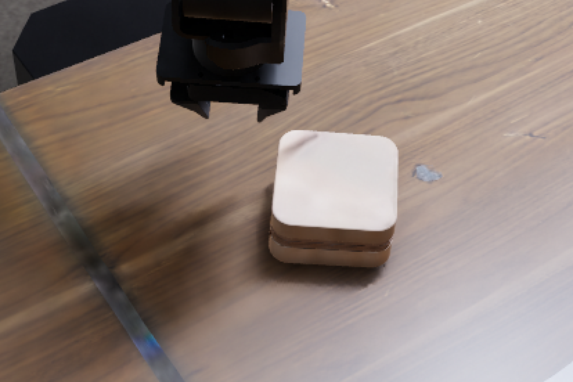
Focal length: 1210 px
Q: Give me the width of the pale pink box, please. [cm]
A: 9.7 cm.
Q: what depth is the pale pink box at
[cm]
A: 93.5 cm.
